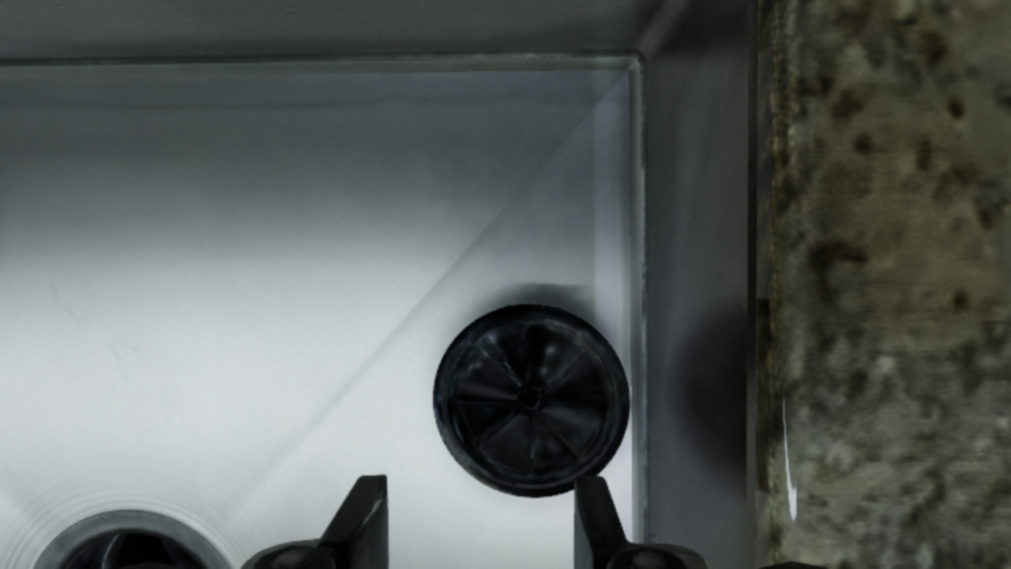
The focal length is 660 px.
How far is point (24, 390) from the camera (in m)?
0.331
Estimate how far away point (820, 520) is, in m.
0.166
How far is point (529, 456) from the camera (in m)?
0.302
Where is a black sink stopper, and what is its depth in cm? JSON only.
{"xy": [502, 423], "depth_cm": 30.3}
